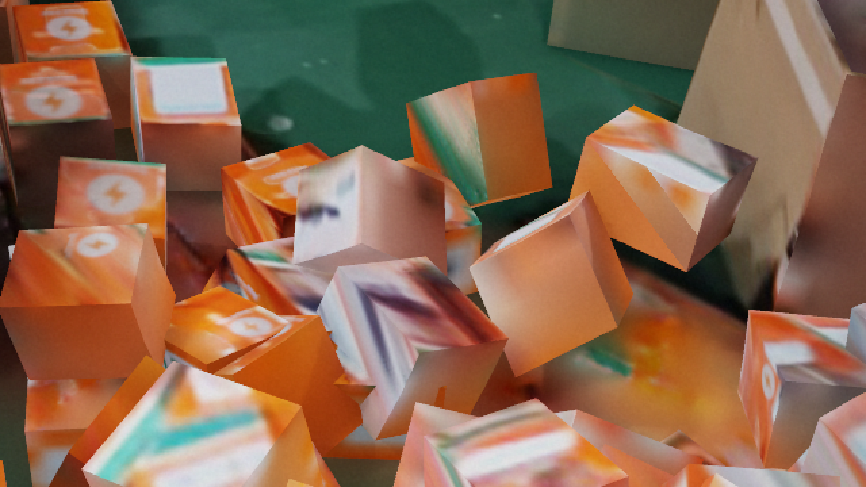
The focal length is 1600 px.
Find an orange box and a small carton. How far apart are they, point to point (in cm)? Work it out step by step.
Orange box: pixel (71, 27), depth: about 75.1 cm
Small carton: pixel (50, 323), depth: about 57.4 cm
Gap in the image plane: about 13.4 cm
Depth gap = 75.1 - 57.4 = 17.7 cm
Total distance = sqrt(gap in the image plane^2 + depth gap^2) = sqrt(13.4^2 + 17.7^2) = 22.2 cm
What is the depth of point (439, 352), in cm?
58.9
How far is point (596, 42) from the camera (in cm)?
84.5
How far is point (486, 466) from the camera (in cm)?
46.1
